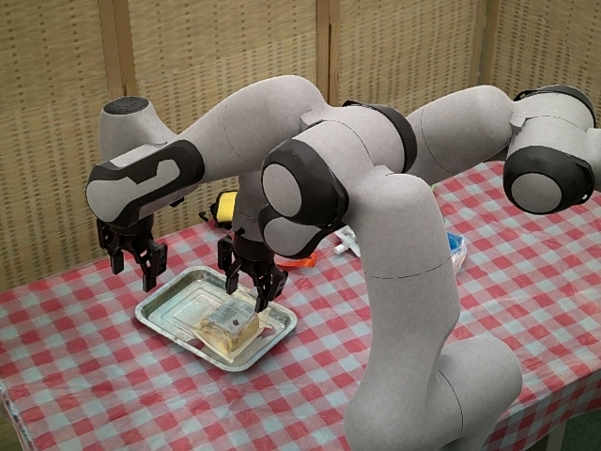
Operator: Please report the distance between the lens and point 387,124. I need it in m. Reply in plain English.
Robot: 1.49 m or so.
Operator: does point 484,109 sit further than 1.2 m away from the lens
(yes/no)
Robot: Yes
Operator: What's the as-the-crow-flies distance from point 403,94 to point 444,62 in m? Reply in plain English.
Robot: My estimate is 0.14 m.
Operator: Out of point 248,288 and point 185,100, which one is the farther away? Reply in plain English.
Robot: That would be point 185,100.
